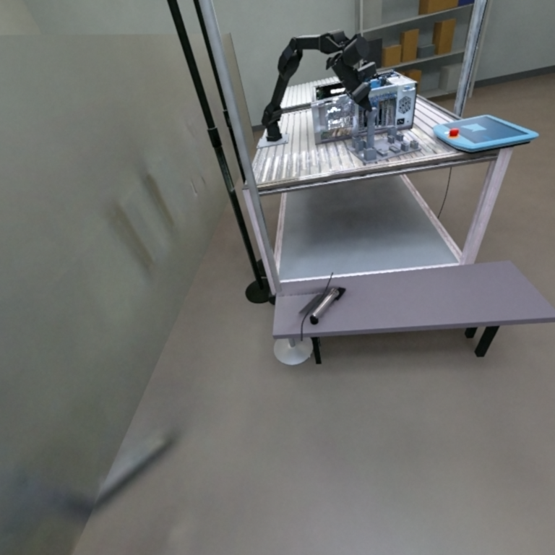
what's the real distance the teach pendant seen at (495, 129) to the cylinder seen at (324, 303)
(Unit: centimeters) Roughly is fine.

83

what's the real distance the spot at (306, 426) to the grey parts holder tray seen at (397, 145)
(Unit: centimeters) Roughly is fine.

111

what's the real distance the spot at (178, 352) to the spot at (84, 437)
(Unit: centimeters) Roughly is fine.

50

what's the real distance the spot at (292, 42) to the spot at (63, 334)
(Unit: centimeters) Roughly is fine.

130

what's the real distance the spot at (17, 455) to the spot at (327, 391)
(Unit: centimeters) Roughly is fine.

95

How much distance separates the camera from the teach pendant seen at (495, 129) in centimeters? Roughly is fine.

94

